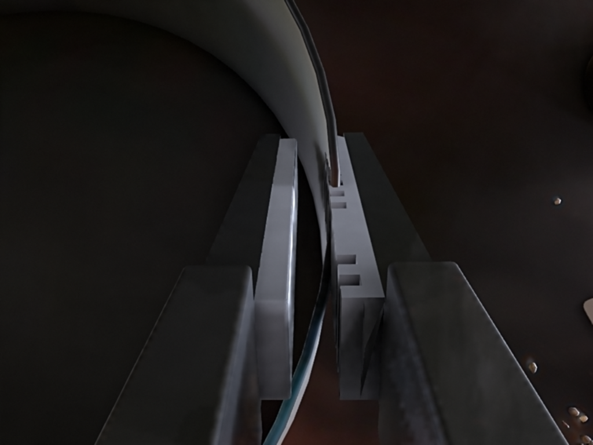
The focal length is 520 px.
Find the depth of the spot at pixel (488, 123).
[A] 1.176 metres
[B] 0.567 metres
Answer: [B] 0.567 metres
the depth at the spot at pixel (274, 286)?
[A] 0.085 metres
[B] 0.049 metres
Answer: [B] 0.049 metres
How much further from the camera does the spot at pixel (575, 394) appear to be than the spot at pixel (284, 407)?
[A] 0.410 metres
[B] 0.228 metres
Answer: [A] 0.410 metres
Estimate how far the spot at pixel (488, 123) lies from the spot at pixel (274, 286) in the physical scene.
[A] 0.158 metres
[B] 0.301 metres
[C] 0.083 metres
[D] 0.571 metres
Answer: [D] 0.571 metres
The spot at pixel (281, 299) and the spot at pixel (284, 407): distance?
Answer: 0.021 metres.
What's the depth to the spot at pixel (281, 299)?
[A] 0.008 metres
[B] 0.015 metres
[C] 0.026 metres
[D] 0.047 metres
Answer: [D] 0.047 metres
